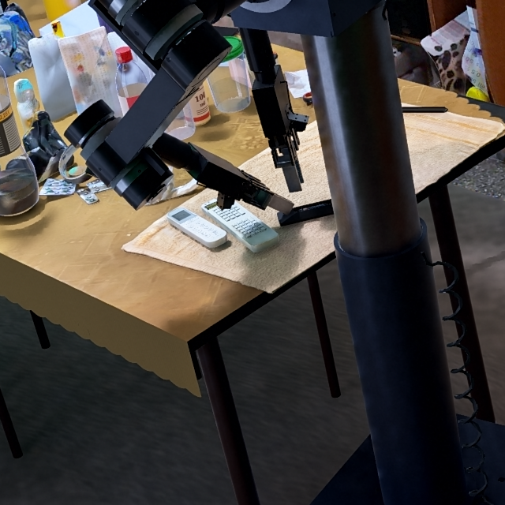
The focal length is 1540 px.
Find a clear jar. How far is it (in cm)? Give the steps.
Position in the image: (232, 96)
Endpoints: (209, 87), (247, 81)
Apparent span = sqrt((247 - 209)^2 + (87 - 81)^2) = 38 px
Physical span ≈ 7.8 cm
Distance from the camera = focal length * physical span / apparent span = 1540 * 7.8 / 38 = 316.1 cm
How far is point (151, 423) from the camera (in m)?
3.634
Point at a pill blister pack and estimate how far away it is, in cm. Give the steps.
Position in the image: (50, 185)
Endpoints: (43, 187), (75, 187)
Apparent span = 75 - 43 = 32 px
Physical span ≈ 6.1 cm
Distance from the camera = focal length * physical span / apparent span = 1540 * 6.1 / 32 = 293.6 cm
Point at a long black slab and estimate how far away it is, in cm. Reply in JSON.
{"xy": [294, 213], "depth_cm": 274.2}
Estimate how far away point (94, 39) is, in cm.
313.0
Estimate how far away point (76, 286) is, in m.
2.681
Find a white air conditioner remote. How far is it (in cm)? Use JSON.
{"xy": [196, 226], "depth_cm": 275.1}
